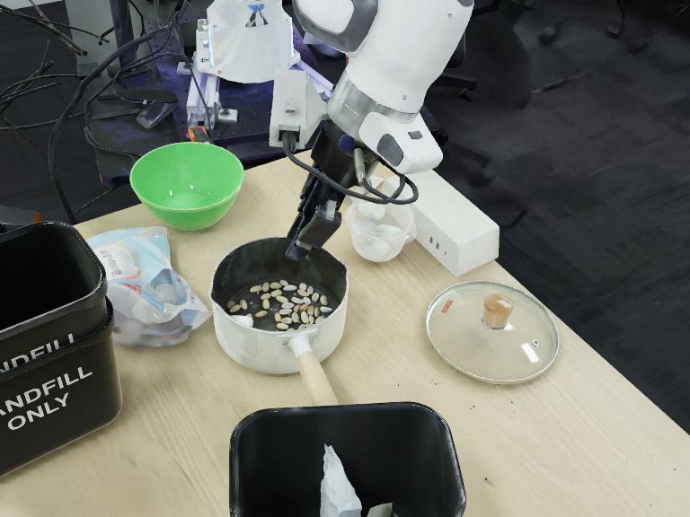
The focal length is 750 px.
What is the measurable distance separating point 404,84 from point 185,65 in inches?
31.26

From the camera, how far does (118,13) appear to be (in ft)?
4.271

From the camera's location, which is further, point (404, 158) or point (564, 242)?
point (564, 242)

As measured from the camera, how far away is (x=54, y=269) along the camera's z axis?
0.781 metres

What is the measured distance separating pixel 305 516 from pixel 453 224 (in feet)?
1.470

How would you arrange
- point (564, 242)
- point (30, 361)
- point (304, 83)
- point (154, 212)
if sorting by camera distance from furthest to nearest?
point (564, 242), point (154, 212), point (304, 83), point (30, 361)

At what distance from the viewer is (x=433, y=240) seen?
3.430 feet

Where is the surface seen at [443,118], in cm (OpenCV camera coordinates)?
(35.5, -50.7, 271.3)

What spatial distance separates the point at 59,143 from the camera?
2.454m

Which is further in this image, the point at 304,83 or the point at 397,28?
the point at 304,83

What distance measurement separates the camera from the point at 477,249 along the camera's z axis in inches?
40.36

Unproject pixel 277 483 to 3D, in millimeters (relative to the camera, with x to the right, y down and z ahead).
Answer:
(-66, 219, 732)

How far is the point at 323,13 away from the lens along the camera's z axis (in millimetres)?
721

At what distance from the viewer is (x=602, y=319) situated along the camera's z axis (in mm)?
2025

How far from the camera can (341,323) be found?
35.51 inches

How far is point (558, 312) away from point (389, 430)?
4.731 ft

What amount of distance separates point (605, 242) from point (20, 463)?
74.15 inches
